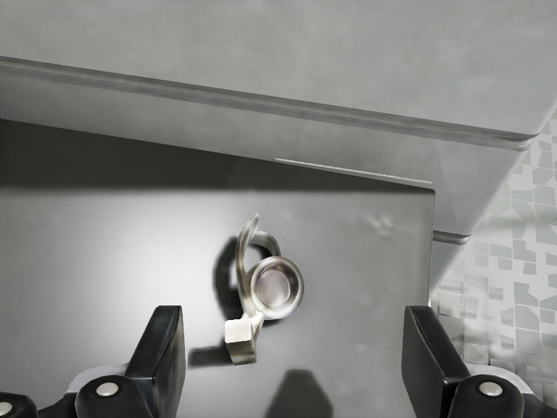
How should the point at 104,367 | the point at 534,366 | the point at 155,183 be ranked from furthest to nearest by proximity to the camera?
the point at 534,366 > the point at 155,183 > the point at 104,367

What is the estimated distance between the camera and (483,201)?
24.2cm

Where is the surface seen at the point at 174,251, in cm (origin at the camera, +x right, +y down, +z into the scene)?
(-3.9, 1.6, 22.1)

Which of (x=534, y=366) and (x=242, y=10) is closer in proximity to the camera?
(x=242, y=10)

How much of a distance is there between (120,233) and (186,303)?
39mm

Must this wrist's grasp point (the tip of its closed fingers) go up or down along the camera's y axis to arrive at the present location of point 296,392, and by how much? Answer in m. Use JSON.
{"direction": "down", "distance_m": 0.028}

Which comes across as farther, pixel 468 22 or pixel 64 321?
pixel 64 321

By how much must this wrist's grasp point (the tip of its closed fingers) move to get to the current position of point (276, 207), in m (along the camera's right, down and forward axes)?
(-0.005, -0.034, 0.069)

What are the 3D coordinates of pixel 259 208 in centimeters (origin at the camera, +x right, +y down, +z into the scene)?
(-0.8, 0.0, 23.1)

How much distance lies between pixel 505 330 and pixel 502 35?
3.619ft

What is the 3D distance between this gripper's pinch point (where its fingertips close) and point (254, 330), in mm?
33

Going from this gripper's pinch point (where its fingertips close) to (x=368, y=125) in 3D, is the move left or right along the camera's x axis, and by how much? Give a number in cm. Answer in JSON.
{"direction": "right", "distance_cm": 2.9}

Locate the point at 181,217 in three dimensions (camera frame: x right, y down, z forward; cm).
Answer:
(-3.8, 0.3, 22.8)

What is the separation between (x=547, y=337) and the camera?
1.155 metres

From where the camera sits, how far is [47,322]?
0.674 feet

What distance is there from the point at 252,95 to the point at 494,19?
8.5 cm

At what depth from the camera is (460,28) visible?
170 mm

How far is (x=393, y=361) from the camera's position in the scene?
20.2cm

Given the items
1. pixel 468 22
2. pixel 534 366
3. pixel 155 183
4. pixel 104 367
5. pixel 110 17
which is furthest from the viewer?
pixel 534 366

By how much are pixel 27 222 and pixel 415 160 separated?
152 millimetres

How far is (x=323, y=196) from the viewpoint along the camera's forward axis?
0.235 m

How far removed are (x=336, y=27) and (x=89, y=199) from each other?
11.9 centimetres

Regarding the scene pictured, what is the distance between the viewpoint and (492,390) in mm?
110

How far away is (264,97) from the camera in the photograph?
0.210m

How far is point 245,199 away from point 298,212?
0.022 metres

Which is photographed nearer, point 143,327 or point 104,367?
point 104,367

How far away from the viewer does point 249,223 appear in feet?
0.680
